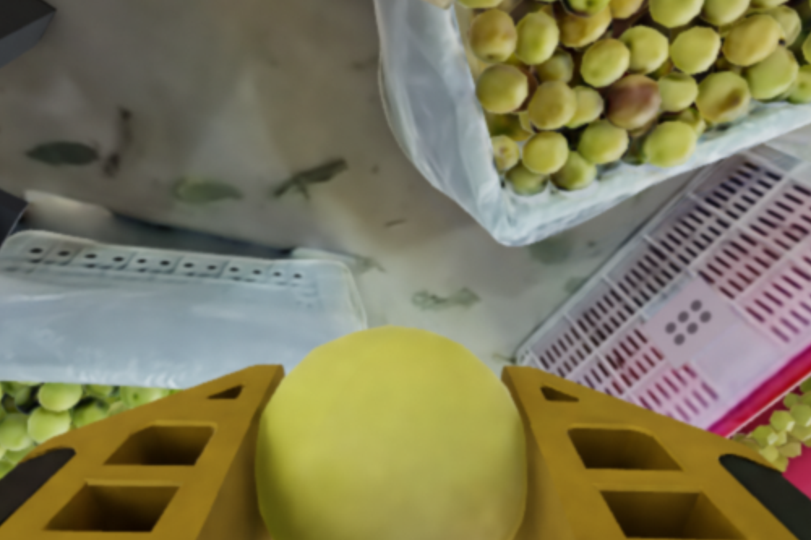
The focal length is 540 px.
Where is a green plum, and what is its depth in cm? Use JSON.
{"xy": [429, 472], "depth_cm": 6.2}
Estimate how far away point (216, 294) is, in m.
0.590
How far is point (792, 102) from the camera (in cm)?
49.9
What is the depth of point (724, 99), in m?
0.456
